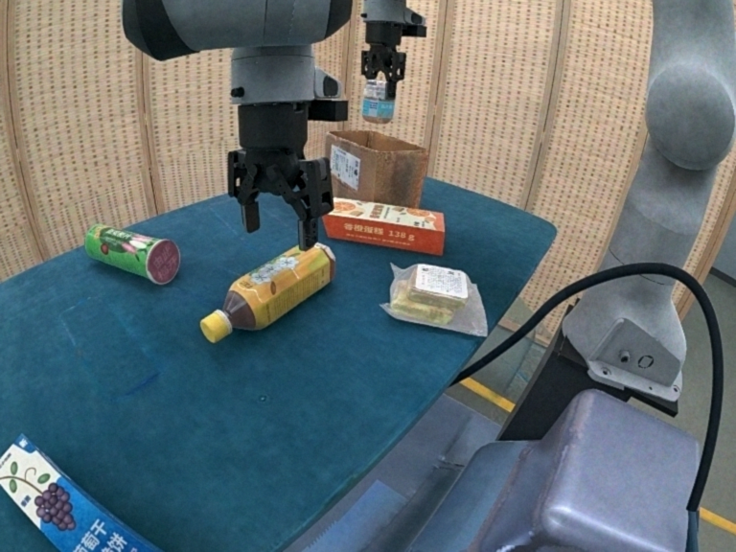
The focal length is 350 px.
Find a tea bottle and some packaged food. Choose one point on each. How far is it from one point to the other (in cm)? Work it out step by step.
Tea bottle: at (284, 292), depth ≈ 41.0 cm
Packaged food: at (466, 312), depth ≈ 42.4 cm
Gap across the image ≈ 22.7 cm
Depth gap = 42.4 − 41.0 = 1.4 cm
Total distance = √(gap across the image² + depth gap²) = √(22.7² + 1.4²) = 22.7 cm
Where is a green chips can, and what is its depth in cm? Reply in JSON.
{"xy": [104, 237], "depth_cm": 46.4}
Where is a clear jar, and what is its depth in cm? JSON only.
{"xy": [382, 115], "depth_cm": 67.1}
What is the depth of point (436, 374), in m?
0.378
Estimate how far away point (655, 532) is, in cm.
16.9
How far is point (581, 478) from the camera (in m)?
0.232
